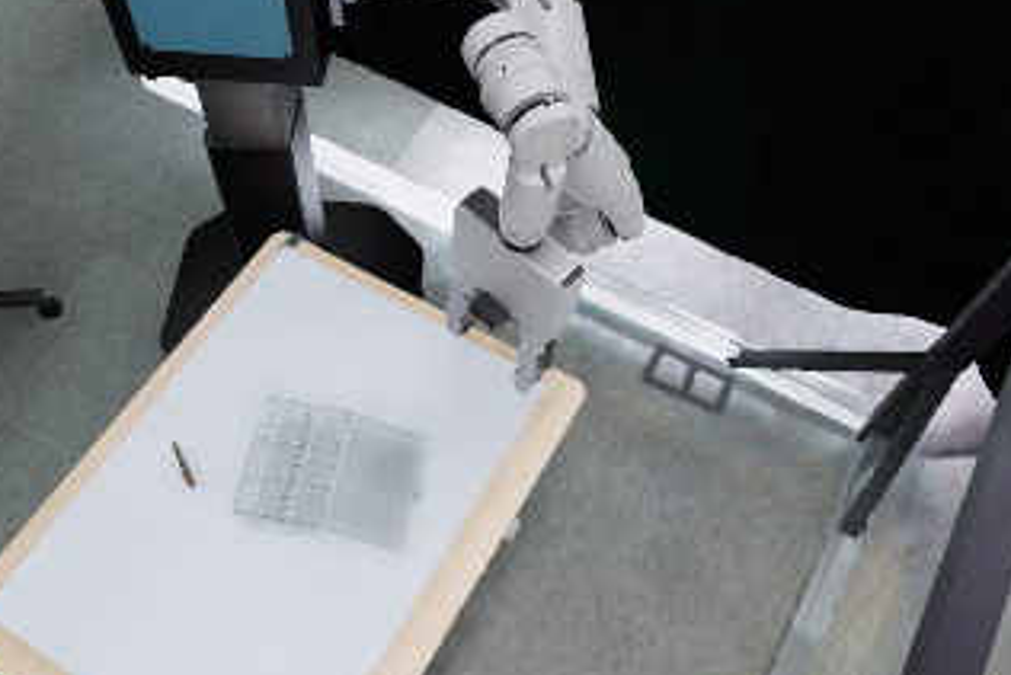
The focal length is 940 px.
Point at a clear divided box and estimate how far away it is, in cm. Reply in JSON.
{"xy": [337, 475], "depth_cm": 131.8}
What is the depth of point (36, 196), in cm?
242.2
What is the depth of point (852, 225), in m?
2.070
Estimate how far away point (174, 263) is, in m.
2.321
